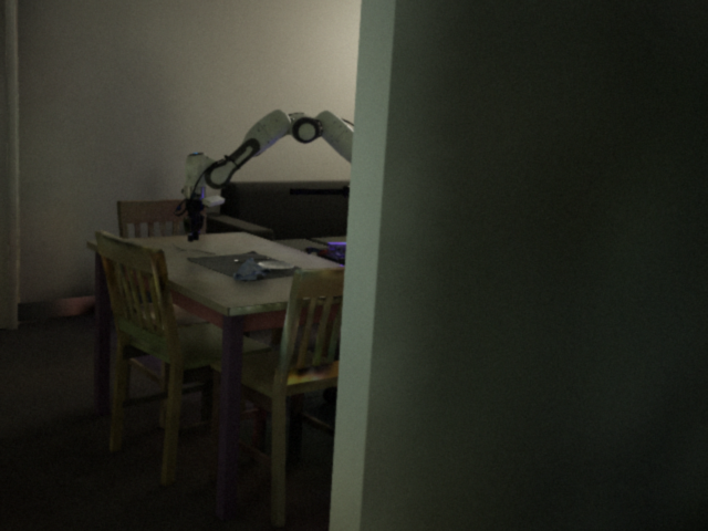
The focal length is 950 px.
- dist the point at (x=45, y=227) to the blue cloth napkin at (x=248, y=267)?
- Approx. 7.7 feet
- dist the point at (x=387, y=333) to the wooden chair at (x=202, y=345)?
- Approx. 5.4 feet
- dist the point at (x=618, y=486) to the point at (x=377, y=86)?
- Approx. 5.0 feet
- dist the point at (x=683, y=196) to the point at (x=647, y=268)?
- Approx. 0.8 feet
